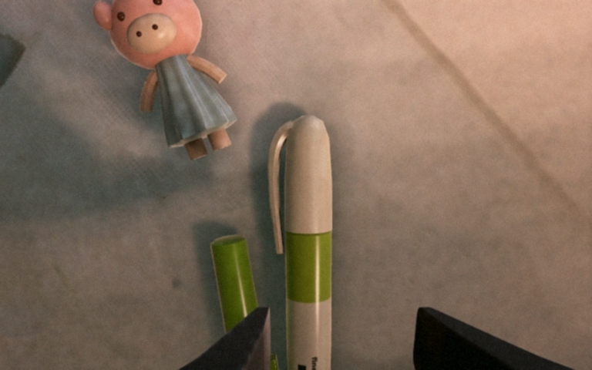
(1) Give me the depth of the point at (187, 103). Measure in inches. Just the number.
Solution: 5.2
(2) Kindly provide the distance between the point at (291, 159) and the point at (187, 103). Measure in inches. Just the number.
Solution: 1.5
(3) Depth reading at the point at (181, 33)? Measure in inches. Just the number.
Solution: 5.1
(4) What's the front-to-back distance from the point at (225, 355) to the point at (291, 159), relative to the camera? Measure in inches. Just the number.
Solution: 3.3
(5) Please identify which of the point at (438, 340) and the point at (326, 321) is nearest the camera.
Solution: point at (438, 340)
